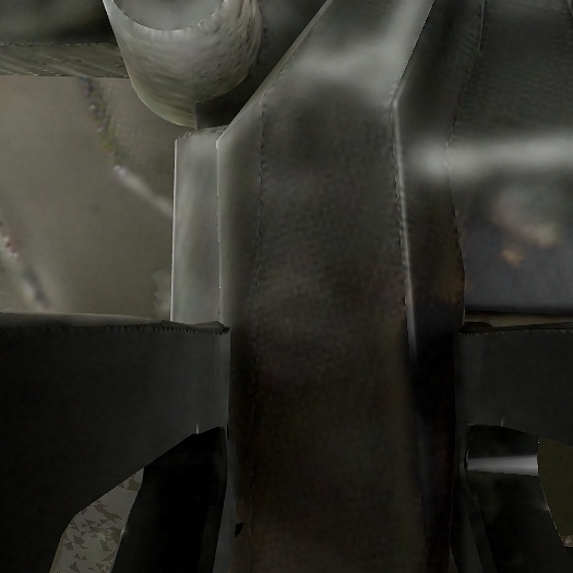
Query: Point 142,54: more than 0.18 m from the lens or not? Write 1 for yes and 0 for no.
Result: 0
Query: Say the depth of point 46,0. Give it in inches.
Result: The camera is 4.1 in from point 46,0.
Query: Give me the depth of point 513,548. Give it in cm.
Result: It's roughly 6.8 cm from the lens.
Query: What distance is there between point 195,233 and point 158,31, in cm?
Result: It comes to 2.4 cm.
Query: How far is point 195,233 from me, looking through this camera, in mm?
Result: It's 95 mm away.
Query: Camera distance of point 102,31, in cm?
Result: Somewhere near 10.3 cm.
